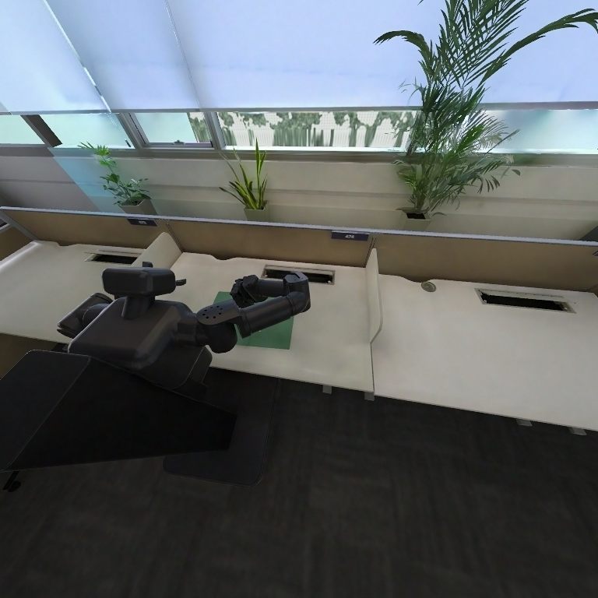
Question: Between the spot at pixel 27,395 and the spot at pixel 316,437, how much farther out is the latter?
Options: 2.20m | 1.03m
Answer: 1.03m

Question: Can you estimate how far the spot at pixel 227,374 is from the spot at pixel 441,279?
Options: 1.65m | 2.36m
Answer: 1.65m

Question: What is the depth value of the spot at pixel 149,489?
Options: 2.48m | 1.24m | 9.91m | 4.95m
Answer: 1.24m

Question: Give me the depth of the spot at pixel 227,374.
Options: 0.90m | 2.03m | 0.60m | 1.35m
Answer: 1.35m

